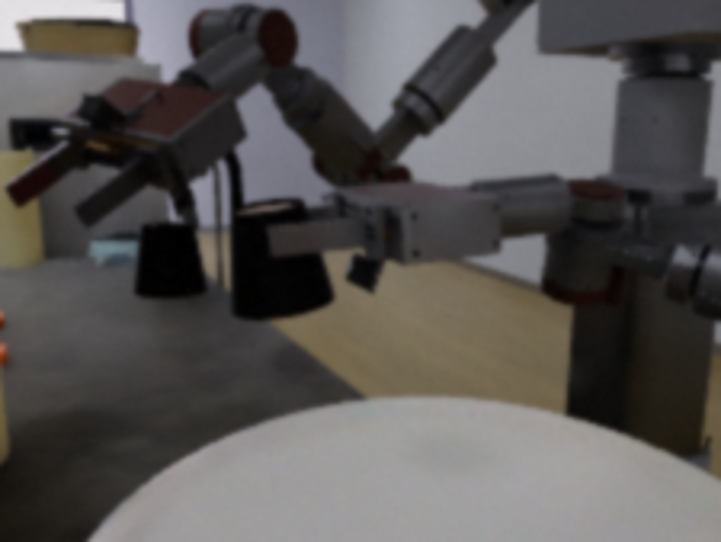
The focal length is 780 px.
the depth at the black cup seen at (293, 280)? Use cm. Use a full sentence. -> From where the picture was taken, the black cup seen at (293, 280) is about 58 centimetres away.
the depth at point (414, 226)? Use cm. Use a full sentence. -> From where the picture was taken, point (414, 226) is about 56 centimetres away.
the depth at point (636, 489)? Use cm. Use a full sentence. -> From where the picture was taken, point (636, 489) is about 9 centimetres away.
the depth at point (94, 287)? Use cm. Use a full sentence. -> From where the picture was taken, point (94, 287) is about 92 centimetres away.
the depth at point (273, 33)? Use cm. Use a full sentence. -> From where the picture was taken, point (273, 33) is about 83 centimetres away.
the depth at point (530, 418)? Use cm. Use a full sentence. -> From where the picture was taken, point (530, 418) is about 11 centimetres away.
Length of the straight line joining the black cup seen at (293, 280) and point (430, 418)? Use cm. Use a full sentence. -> The vector from the black cup seen at (293, 280) to point (430, 418) has a length of 47 centimetres.
